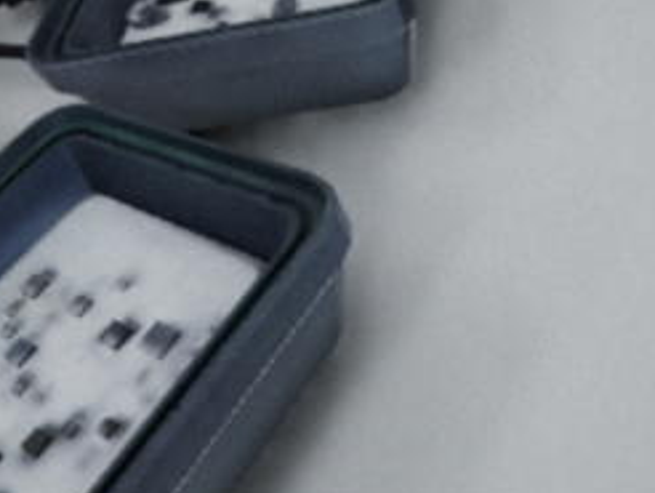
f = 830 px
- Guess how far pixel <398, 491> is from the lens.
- Approx. 17.8 centimetres
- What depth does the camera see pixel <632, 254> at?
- Approx. 19.2 centimetres
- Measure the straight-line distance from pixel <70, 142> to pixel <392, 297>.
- Approx. 9.6 centimetres
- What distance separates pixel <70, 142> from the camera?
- Approx. 22.8 centimetres
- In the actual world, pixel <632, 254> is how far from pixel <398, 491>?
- Approx. 7.7 centimetres
